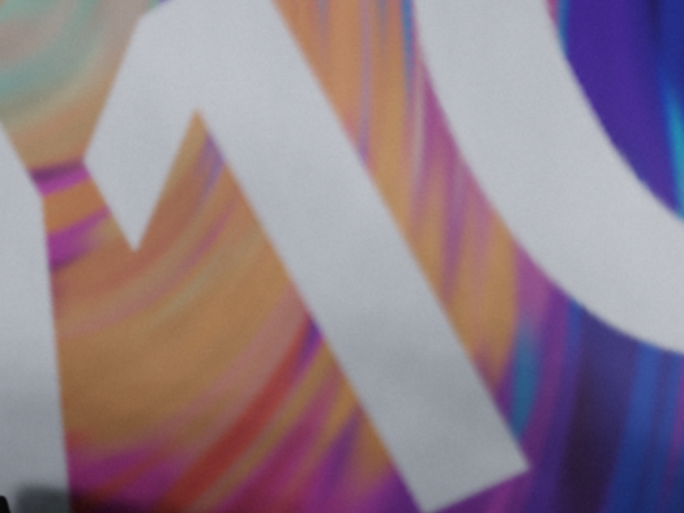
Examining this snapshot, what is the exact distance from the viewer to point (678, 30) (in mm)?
84

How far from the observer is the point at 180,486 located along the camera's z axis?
103mm

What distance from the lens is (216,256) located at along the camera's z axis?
9.8cm

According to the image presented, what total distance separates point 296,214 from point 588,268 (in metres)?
0.036

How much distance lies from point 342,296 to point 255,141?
0.073 feet

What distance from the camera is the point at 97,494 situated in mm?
105

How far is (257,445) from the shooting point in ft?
0.327

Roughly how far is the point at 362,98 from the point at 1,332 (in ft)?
0.191

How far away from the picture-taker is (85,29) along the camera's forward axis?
0.318 ft

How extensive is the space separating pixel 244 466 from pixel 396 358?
2.5 cm

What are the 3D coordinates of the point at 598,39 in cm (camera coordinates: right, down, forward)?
(2.9, -2.5, 8.5)

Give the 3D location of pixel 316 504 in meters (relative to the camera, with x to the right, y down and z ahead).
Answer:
(-0.003, 0.032, 0.099)

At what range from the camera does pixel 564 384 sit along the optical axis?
0.091 metres

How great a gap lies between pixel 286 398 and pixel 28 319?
0.121ft

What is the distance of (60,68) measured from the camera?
98 mm

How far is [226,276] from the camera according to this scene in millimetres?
98

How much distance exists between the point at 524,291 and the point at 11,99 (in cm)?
7.0

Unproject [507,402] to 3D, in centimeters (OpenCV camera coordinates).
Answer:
(2.0, 1.8, 9.3)
